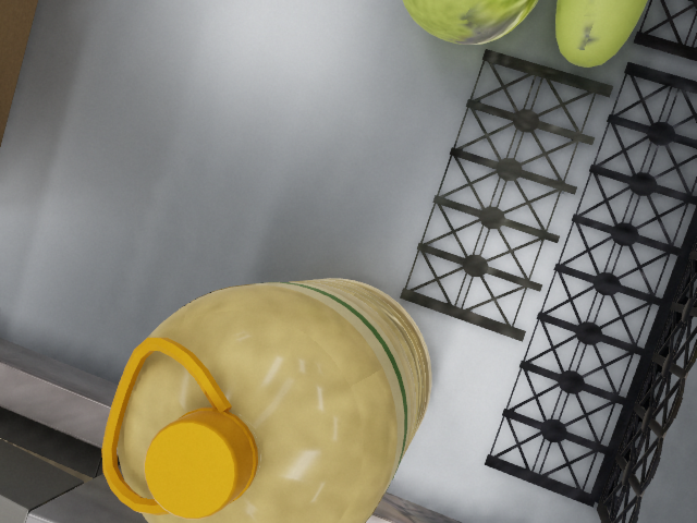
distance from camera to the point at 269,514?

Its depth is about 412 mm.

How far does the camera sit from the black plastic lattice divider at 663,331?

652 mm from the camera.

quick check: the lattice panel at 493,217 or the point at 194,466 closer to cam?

It's the point at 194,466.

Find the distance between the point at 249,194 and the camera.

Somewhere near 731 mm.

